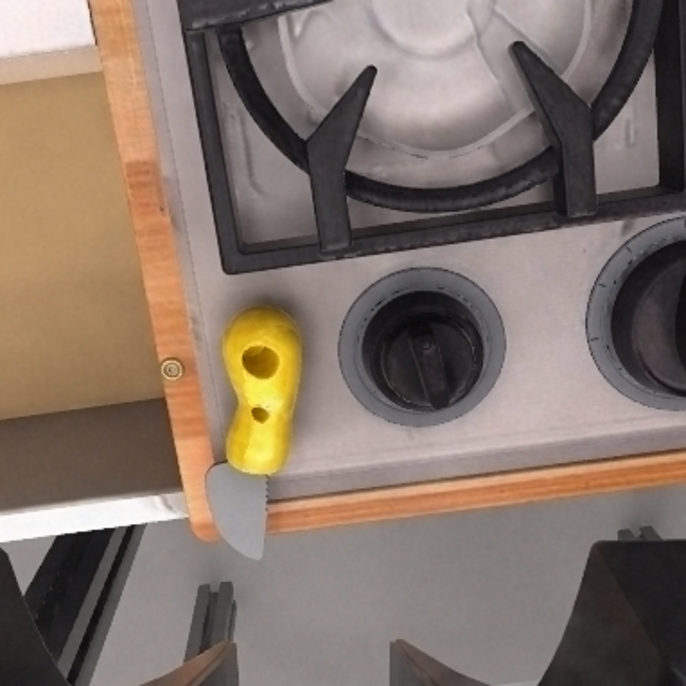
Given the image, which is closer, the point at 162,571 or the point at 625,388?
the point at 625,388

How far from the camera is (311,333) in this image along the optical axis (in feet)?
0.73

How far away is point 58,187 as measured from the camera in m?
0.30

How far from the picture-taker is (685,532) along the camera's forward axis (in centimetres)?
89.4

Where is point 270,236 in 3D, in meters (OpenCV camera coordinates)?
(-0.022, -0.033, 0.213)

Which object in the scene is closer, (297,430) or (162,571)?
(297,430)

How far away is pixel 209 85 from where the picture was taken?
0.603 feet

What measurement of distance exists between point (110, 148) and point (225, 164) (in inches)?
5.12

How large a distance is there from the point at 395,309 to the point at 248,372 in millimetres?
47

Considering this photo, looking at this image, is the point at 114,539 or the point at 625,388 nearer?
the point at 625,388

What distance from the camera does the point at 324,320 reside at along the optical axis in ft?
0.73

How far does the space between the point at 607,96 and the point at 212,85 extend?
0.11 meters

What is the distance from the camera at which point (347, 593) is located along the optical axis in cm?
89.4

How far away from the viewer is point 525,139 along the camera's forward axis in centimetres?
20.8

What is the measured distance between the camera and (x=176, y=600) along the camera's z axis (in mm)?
884

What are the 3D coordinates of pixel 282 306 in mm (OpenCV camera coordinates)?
(-19, -12, 220)

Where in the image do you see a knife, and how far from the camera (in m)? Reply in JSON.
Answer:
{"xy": [239, 494], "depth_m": 0.231}

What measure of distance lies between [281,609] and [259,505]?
71.3 cm

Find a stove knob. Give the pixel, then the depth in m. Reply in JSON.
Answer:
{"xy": [437, 358], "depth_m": 0.205}
